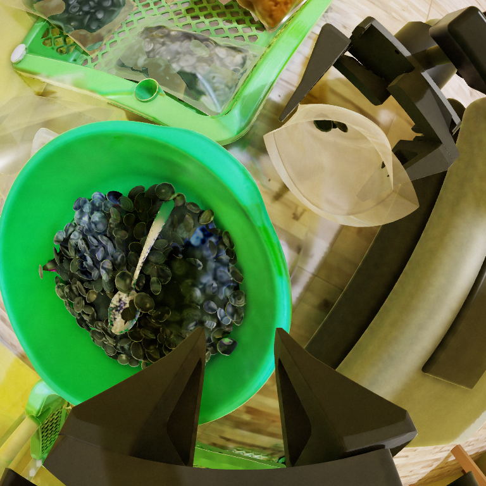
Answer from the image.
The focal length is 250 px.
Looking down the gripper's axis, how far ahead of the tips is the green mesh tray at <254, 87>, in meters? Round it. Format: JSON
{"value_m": 0.19}

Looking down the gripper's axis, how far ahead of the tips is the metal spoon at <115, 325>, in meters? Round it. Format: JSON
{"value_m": 0.12}

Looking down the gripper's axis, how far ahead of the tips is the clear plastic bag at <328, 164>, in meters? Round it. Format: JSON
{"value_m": 0.11}

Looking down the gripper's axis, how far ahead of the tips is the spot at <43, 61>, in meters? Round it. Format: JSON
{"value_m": 0.16}

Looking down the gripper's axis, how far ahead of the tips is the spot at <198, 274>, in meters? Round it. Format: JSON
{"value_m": 0.17}

